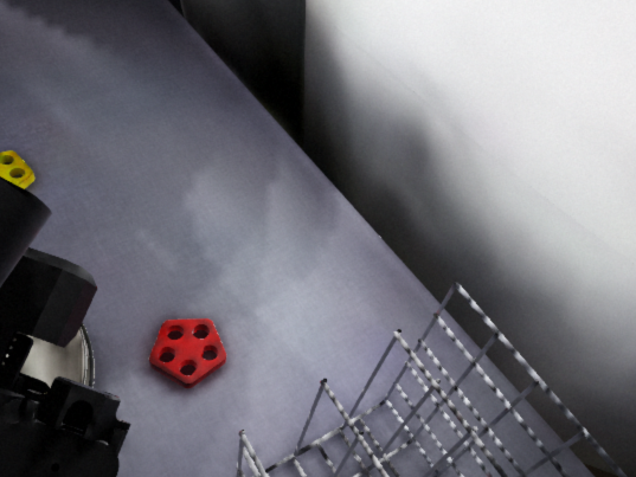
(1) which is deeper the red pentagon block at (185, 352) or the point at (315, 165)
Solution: Comparing the point at (315, 165) and the red pentagon block at (185, 352), the more distant object is the point at (315, 165).
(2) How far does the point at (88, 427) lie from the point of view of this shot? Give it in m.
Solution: Relative to the camera, the point at (88, 427) sits at a depth of 0.229 m.
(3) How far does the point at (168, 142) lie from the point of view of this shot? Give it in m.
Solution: The point at (168, 142) sits 0.552 m from the camera.
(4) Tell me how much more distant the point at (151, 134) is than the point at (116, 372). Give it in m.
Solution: The depth of the point at (151, 134) exceeds that of the point at (116, 372) by 0.152 m.
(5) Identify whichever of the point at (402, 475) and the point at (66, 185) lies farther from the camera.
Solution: Between the point at (402, 475) and the point at (66, 185), the more distant from the lens is the point at (66, 185).
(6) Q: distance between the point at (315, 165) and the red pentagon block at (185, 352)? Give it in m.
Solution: In the real scene, the point at (315, 165) and the red pentagon block at (185, 352) are separated by 0.235 m, point to point.
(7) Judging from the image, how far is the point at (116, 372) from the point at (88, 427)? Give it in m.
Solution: The point at (116, 372) and the point at (88, 427) sit about 0.181 m from each other.
